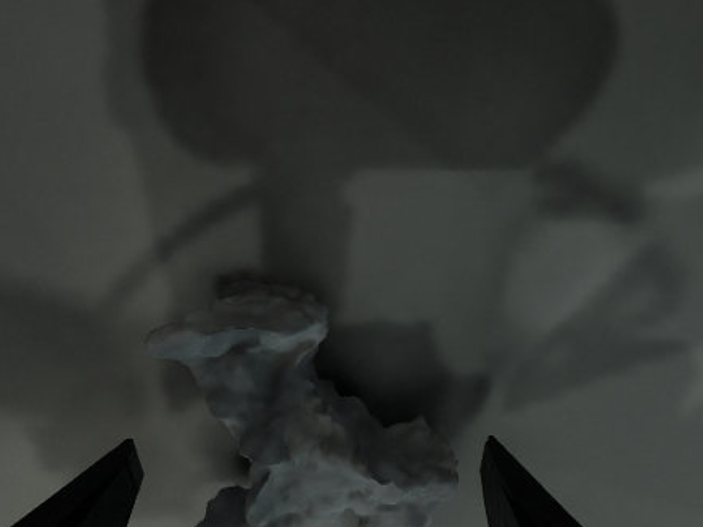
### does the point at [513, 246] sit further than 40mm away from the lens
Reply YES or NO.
YES

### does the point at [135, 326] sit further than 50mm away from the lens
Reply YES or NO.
YES

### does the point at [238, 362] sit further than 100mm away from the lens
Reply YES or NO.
NO

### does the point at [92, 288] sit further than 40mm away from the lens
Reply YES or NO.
YES

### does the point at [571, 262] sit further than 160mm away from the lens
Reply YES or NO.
NO

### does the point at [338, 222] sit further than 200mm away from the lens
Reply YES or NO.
NO

